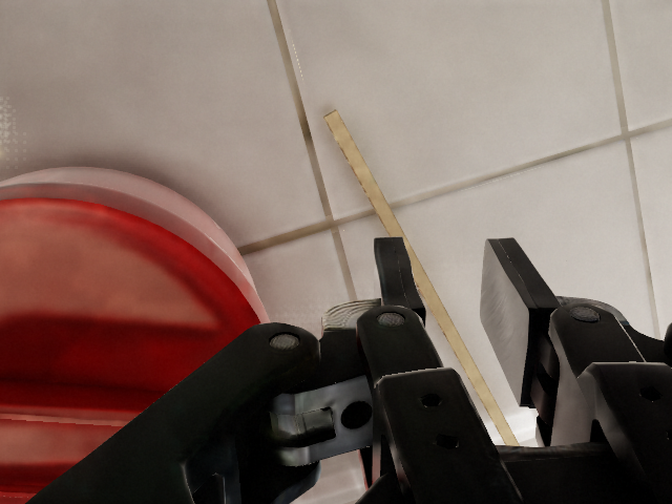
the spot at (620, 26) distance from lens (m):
0.257
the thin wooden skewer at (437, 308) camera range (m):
0.264
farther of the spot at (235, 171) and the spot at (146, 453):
spot at (235, 171)
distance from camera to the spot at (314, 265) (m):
0.256
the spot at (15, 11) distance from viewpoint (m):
0.221
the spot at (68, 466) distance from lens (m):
0.182
